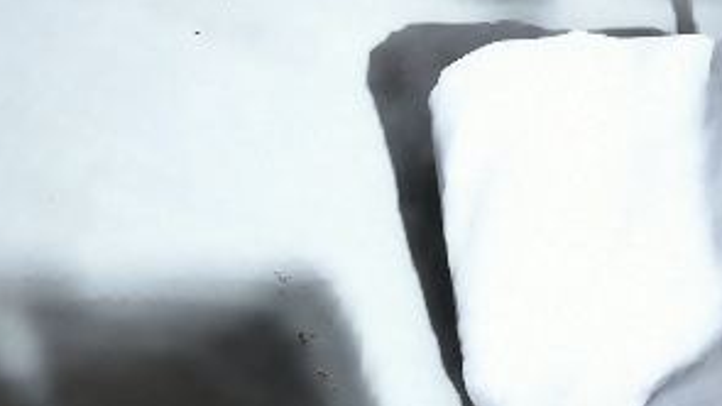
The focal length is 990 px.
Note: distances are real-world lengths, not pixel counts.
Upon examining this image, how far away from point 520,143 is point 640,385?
4.9 centimetres

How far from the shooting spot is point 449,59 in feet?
0.656

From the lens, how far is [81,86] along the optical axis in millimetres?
197

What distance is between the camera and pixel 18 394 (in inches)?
7.14

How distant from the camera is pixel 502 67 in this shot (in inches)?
6.88

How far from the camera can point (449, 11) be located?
0.665 feet

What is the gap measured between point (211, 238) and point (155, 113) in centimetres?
2.8

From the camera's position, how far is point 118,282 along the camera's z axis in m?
0.187

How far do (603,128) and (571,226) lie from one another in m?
0.021

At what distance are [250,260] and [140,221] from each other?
2.3 centimetres

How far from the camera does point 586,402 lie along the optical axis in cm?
17.5

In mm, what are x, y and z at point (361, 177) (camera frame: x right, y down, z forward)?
(0, -5, 194)

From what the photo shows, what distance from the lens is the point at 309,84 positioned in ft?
0.650

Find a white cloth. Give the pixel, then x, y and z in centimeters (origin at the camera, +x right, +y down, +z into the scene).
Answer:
(615,258), at (4.6, 1.0, 17.9)

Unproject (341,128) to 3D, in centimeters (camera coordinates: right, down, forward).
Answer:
(-0.4, -1.4, 19.6)
